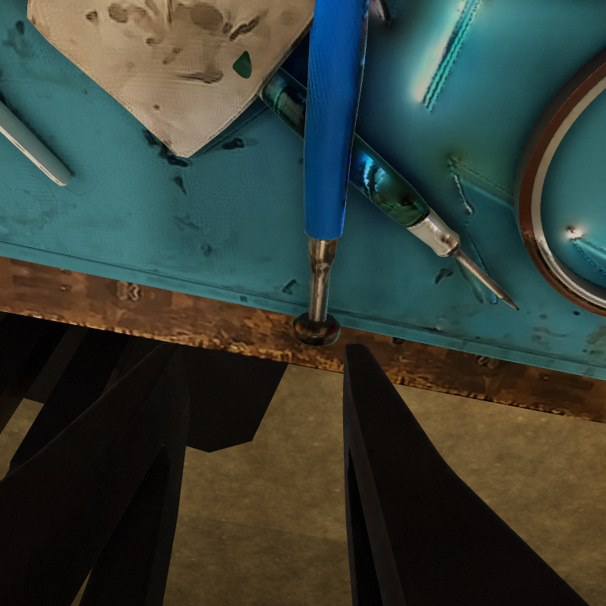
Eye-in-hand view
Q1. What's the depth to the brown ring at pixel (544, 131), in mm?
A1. 146 mm.

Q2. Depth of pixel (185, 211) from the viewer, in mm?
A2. 177 mm.

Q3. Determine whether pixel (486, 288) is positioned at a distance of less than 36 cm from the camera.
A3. Yep.

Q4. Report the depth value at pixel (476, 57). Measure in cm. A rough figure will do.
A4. 14 cm.

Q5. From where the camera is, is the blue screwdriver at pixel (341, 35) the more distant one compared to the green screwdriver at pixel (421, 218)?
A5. Nope.

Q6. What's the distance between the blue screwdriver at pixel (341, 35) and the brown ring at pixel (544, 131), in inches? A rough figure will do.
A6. 2 in.

